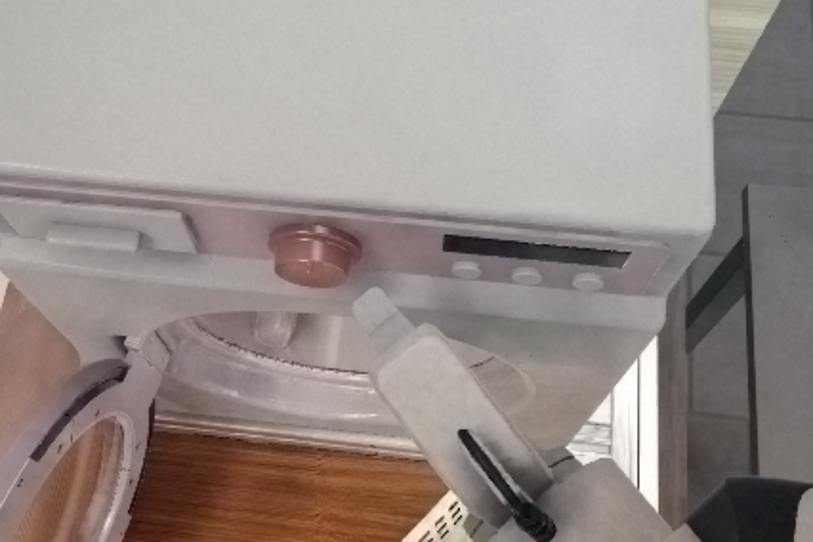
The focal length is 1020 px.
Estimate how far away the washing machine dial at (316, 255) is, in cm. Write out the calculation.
Real size ≈ 4.5 cm
Opposite edges: (274, 255), (362, 255)
Size in the image = 362 − 274 = 88 px
Distance from the camera = focal length × real size ÷ size in the image = 1020 × 4.5 ÷ 88 = 52.2 cm
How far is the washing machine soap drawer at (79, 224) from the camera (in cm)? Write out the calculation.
Real size ≈ 10.1 cm
Opposite edges: (4, 217), (192, 235)
Size in the image = √((192 − 4)² + (235 − 217)²) = 189 px
Distance from the camera = focal length × real size ÷ size in the image = 1020 × 10.1 ÷ 189 = 54.5 cm
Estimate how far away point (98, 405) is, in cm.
64.9
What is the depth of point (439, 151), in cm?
48.6
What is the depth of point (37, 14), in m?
0.526
